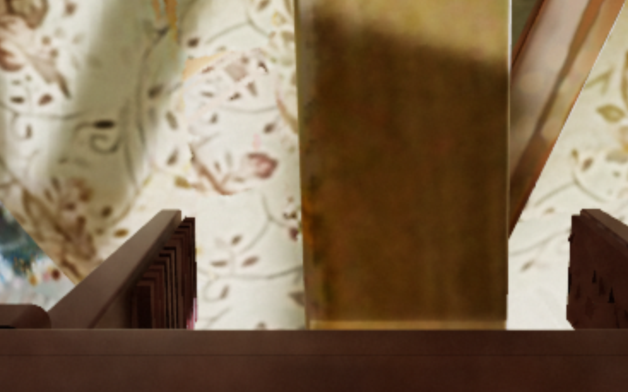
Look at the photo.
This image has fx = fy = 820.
How much distance separates the camera from pixel (440, 137), in centimeters? Tell me briefly.
I'd say 14.1 cm.
What's the distance from my viewpoint to pixel (380, 314), in centimeters? Tell me briefly.
Pixel (380, 314) sits about 14.8 cm away.
is pixel (580, 336) nearer to camera compared to pixel (479, 240)
True or false?
True
what depth is pixel (563, 21) at
Measure in centimeters. Tell me briefly.
Roughly 38.7 cm.
